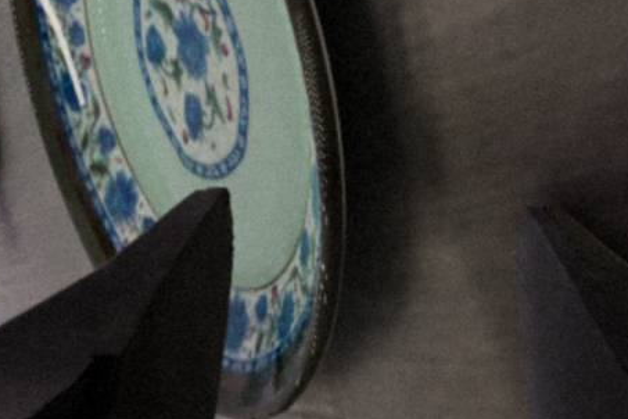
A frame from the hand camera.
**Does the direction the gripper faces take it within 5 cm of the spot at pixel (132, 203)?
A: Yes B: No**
B: No

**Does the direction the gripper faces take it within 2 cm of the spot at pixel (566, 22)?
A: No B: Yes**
A: No

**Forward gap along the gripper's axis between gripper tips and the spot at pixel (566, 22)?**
1.5 cm

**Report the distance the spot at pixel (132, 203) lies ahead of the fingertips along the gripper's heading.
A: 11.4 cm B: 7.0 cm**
B: 7.0 cm

